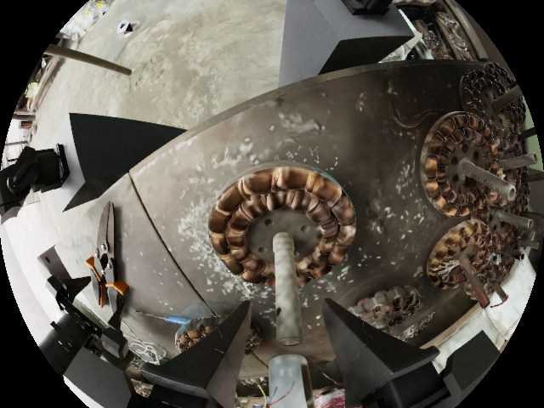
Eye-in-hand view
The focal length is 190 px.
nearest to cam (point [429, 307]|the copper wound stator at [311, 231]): The copper wound stator at [311, 231]
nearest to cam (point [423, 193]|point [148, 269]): Point [423, 193]
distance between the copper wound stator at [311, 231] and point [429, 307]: 38.7cm
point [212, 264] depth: 22.5cm
